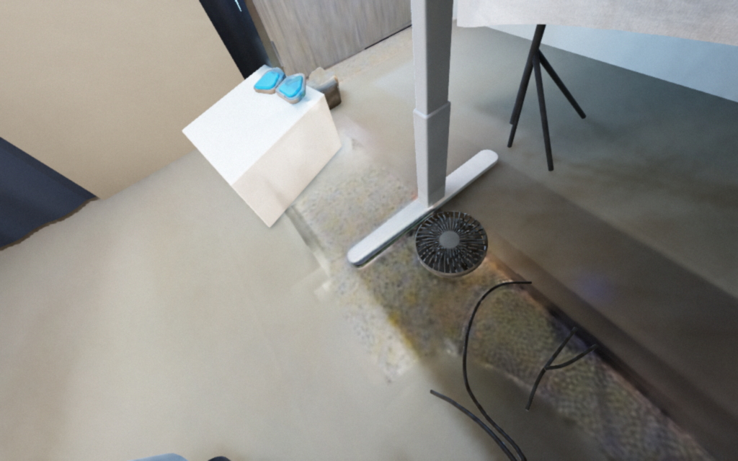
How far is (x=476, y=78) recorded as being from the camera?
1.311 metres

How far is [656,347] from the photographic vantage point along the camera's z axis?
24.87 inches

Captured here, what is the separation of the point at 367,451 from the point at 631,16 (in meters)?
1.082

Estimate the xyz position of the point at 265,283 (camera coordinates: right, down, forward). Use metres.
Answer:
(-0.355, 0.182, 0.926)

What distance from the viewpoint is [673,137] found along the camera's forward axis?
3.031 ft

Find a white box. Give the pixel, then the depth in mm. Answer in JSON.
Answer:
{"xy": [276, 160], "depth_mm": 955}

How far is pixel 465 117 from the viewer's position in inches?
46.36

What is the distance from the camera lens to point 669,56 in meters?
1.021

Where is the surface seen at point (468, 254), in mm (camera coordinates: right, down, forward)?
(275, 67, 748)

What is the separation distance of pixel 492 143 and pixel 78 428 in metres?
1.647

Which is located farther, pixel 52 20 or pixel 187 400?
pixel 52 20

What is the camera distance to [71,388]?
85.8 cm

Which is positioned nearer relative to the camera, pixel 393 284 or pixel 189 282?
pixel 393 284

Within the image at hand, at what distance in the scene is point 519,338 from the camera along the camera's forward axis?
69.5 cm

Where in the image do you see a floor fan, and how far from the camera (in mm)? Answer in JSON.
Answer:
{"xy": [455, 245], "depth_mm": 770}

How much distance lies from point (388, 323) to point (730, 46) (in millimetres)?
1445

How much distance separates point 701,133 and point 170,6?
78.68 inches

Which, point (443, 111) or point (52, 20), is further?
point (52, 20)

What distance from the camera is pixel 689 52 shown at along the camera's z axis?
3.200 feet
